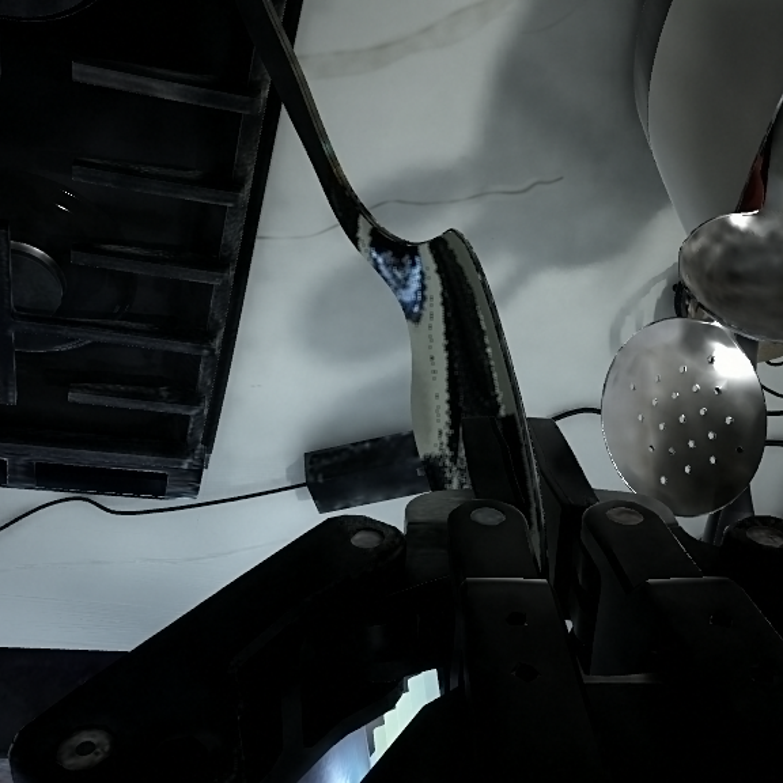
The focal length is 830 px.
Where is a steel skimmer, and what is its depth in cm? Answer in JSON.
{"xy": [719, 483], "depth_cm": 36.1}
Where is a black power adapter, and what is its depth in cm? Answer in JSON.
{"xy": [379, 466], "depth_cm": 66.2}
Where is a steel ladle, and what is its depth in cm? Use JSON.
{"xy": [729, 276], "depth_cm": 32.7}
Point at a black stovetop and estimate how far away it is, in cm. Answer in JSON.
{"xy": [235, 201], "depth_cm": 46.8}
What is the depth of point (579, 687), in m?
0.085
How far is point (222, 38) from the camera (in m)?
0.447
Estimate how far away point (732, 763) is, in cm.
8.0
